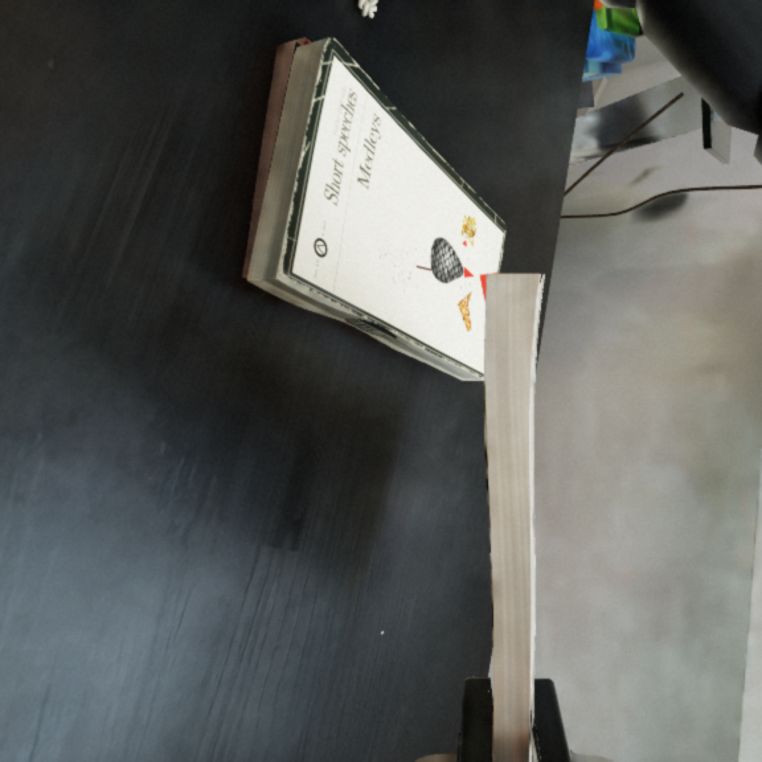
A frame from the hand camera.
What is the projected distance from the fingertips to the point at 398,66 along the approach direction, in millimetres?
217
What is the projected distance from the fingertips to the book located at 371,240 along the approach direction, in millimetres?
136
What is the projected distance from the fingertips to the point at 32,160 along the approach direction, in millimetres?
40
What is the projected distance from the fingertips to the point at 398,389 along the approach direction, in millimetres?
204
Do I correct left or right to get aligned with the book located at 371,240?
left
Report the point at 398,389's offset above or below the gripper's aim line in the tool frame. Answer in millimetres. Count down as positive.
-61
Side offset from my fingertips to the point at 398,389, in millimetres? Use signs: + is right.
-51
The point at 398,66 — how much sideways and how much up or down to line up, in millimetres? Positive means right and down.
-51, -241
